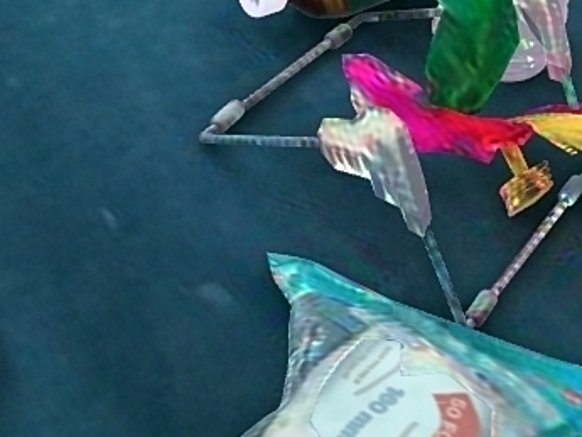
<question>Give me the range from the camera to the colourful toy at pixel (466,70). I need it in cm.</question>
<answer>approx. 75.8 cm</answer>
<question>The point at (358,412) and the colourful toy at pixel (466,70): distance, in cm?</question>
<answer>approx. 22.0 cm</answer>
<question>Let me check the distance from the point at (554,426) to the point at (493,366). I need it in cm.</question>
<answer>approx. 4.2 cm</answer>
<question>Depth estimate for the point at (493,366), please. I need it in cm.</question>
<answer>approx. 69.0 cm</answer>
